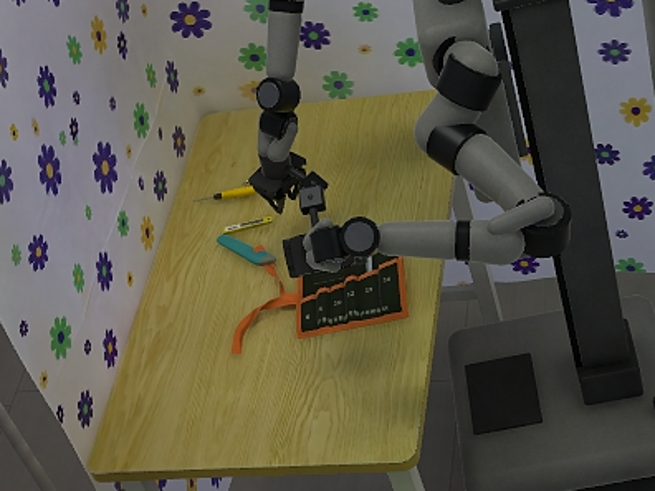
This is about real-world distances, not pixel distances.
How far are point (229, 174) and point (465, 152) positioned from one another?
0.81m

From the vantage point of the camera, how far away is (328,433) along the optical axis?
2.41 meters

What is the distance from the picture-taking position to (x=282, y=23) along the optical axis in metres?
2.53

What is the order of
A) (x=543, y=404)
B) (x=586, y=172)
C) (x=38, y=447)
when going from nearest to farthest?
(x=586, y=172) → (x=543, y=404) → (x=38, y=447)

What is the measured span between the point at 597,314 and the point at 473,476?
1.406 ft

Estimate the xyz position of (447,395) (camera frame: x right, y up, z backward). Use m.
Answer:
(0.285, -0.357, -3.377)

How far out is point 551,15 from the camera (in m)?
2.37

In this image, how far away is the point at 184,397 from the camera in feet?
8.38

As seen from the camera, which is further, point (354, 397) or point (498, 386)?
point (498, 386)

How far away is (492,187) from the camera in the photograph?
7.435 ft

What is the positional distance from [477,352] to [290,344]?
0.74m

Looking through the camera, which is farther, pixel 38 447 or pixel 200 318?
pixel 38 447

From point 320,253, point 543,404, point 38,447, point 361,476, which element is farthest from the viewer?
point 38,447

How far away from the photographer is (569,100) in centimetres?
249.3

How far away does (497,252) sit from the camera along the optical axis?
218.1 cm

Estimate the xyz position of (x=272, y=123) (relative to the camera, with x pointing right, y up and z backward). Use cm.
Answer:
(-10.1, 22.4, -259.5)

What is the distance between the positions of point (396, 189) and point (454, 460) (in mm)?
748

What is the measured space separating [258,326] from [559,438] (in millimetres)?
740

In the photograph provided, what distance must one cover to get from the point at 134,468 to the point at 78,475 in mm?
1086

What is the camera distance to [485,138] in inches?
90.91

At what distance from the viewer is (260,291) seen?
8.869ft

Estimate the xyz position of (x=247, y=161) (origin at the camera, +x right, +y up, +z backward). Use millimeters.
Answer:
(-170, 178, -3004)
